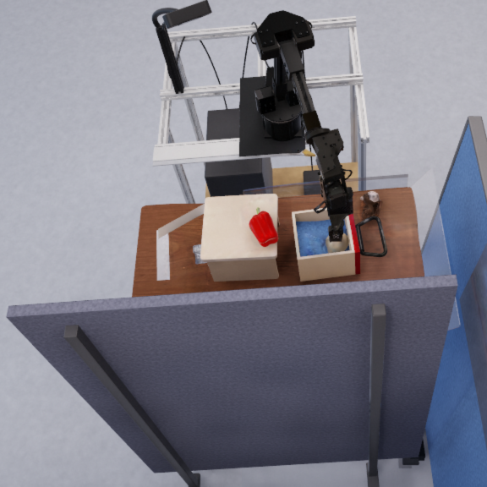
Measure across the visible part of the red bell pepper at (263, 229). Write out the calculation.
Real size ≈ 6.5 cm
Opposite edges: (255, 214), (272, 243)
Apparent size = √((272 - 255)² + (243 - 214)²) = 34 px
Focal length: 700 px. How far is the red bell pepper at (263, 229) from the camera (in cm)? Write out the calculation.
Depth = focal length · real size / apparent size = 700 · 6.5 / 34 = 133.8 cm
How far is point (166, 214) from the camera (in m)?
1.55
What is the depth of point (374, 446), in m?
1.67
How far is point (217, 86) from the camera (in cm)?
172.4
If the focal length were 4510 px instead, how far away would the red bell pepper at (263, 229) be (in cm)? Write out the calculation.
Depth = focal length · real size / apparent size = 4510 · 6.5 / 34 = 862.2 cm
